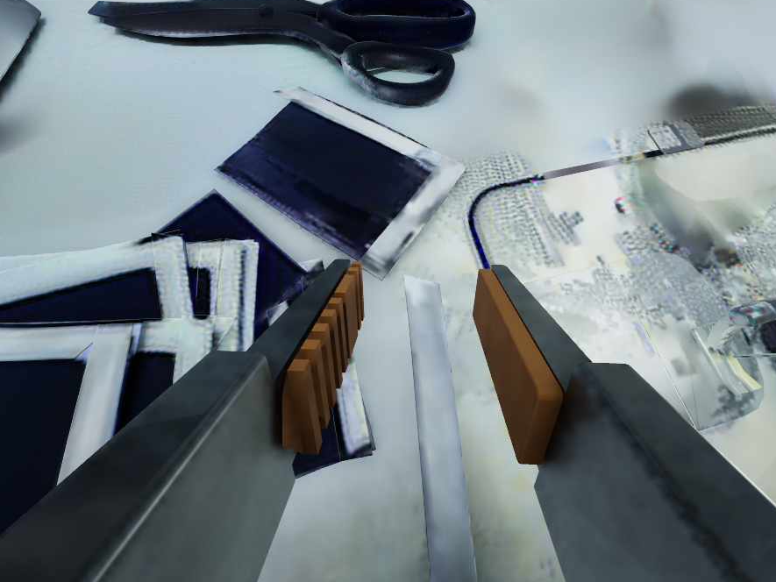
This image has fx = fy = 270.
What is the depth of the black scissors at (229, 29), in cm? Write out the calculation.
Actual size ≈ 22.4 cm
Edge pixels: (96, 16), (444, 50)
Apparent size = √((444 − 96)² + (50 − 16)²) = 350 px
Depth = focal length × actual size ÷ apparent size = 270 × 22.4 ÷ 350 = 17.3 cm
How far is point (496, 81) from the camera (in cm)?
17.0
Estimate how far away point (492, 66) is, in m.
0.174
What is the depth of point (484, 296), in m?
0.061
